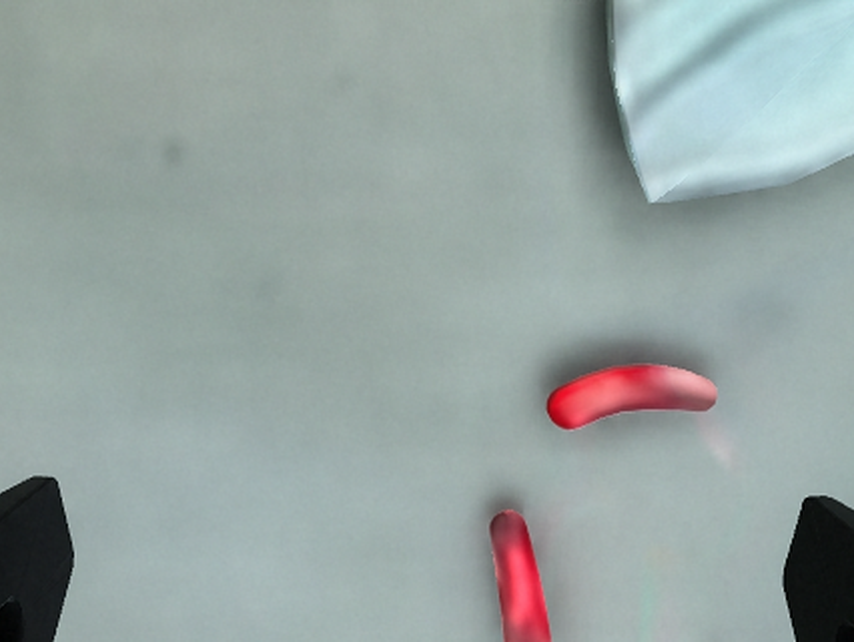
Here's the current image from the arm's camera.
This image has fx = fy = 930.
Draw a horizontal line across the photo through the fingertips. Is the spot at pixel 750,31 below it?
no

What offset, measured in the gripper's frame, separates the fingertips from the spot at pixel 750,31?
right 38 mm, then up 53 mm, then forward 29 mm

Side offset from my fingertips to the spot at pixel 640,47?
right 26 mm

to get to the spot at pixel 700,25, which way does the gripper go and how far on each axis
right 32 mm, then up 54 mm, then forward 31 mm

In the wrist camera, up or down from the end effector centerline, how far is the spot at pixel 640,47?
up 51 mm

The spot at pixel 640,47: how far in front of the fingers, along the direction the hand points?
32 mm

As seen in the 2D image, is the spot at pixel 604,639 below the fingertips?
yes

